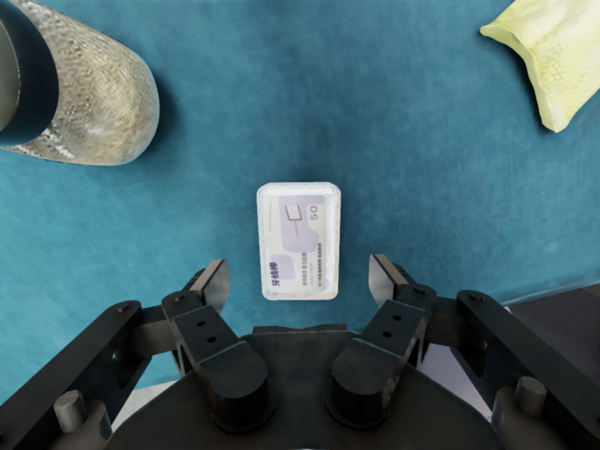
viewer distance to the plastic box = 187 mm
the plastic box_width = 58 mm
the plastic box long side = 90 mm
